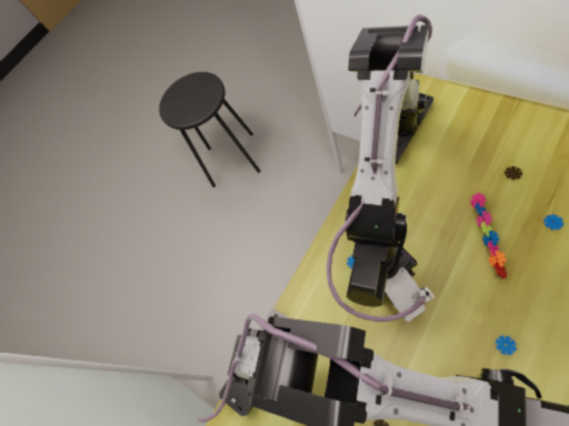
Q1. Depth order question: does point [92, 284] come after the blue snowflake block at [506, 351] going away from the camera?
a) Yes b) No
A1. a) Yes

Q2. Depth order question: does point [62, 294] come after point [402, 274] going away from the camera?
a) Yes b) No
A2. a) Yes

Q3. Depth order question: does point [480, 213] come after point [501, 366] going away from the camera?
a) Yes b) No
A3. a) Yes

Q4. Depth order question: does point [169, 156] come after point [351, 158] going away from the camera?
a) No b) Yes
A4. b) Yes

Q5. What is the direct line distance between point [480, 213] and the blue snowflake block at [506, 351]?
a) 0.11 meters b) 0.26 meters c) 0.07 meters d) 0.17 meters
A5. b) 0.26 meters

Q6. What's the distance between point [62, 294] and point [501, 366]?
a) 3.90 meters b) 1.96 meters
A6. b) 1.96 meters

